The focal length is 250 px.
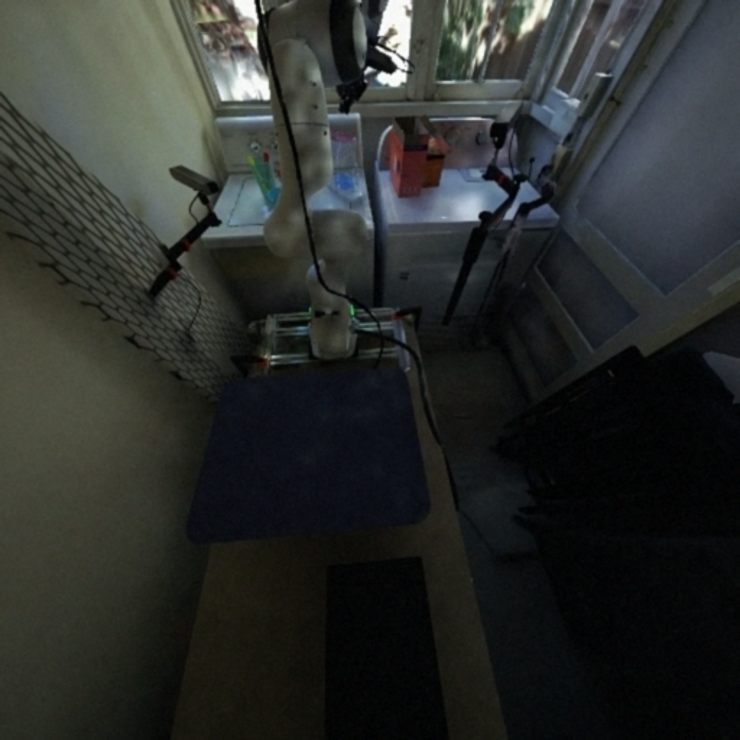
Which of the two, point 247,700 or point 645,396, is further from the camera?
point 645,396

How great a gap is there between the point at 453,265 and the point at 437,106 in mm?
889

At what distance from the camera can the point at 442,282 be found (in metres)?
1.277

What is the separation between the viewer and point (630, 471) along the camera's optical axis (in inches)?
30.40

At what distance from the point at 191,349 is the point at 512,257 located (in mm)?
1406

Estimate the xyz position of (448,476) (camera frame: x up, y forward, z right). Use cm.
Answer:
(-29.9, 69.3, 22.1)

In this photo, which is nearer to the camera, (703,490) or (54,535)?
(54,535)

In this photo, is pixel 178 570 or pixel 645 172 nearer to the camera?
pixel 178 570

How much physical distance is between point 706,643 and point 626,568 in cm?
18.0

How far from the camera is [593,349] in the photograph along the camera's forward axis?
1118mm

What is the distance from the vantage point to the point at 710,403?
70.7 cm

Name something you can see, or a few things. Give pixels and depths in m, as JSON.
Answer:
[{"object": "green plastic cup", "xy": [266, 182], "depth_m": 1.025}, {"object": "orange box", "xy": [405, 136], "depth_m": 0.949}]

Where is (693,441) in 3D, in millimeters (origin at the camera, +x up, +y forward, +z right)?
(-188, 649, 849)

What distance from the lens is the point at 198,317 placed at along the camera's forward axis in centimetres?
86.9

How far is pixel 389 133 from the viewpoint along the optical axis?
1.197 m

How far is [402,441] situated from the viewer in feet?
1.688

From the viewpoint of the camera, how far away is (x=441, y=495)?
0.654 meters

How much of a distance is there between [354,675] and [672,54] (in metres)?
1.887
